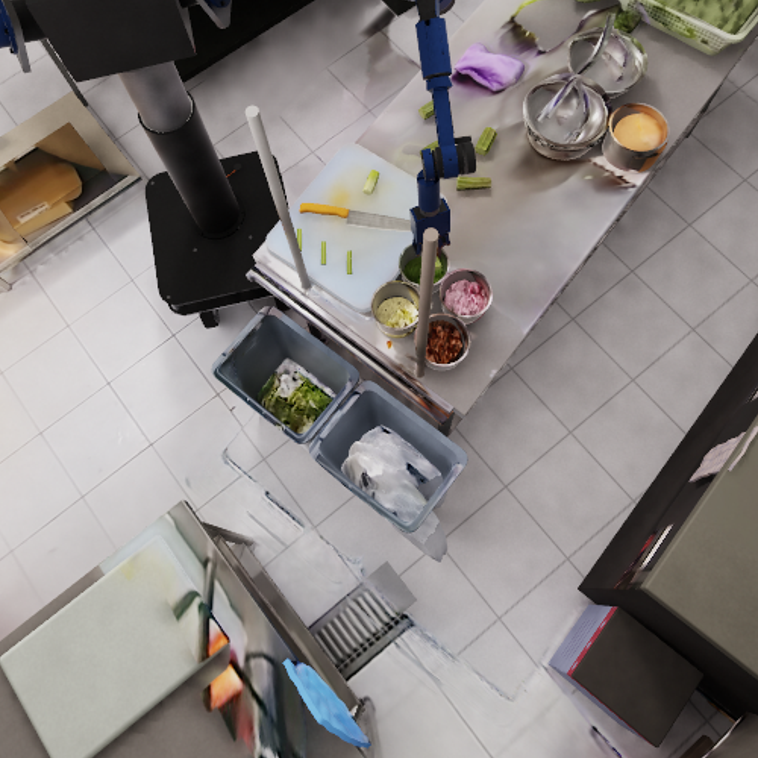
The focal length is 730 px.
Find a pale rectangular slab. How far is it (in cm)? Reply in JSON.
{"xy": [72, 705], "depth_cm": 159.0}
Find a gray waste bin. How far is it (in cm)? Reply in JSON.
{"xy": [284, 370], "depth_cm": 250.5}
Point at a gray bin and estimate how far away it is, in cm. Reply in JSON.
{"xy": [385, 429], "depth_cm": 218.4}
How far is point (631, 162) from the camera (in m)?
1.900
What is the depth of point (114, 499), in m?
2.617
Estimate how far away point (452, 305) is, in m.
1.818
